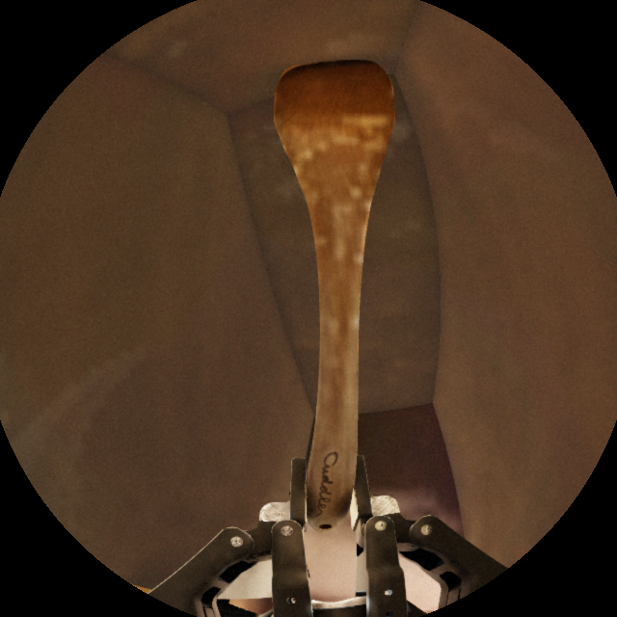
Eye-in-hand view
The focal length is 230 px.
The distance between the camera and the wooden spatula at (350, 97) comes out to 10.6 centimetres.
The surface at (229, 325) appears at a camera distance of 13.7 centimetres.
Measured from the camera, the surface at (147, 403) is 6.8 centimetres away.
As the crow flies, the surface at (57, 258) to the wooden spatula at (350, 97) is 18.1 centimetres.
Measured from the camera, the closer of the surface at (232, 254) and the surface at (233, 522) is the surface at (233, 522).
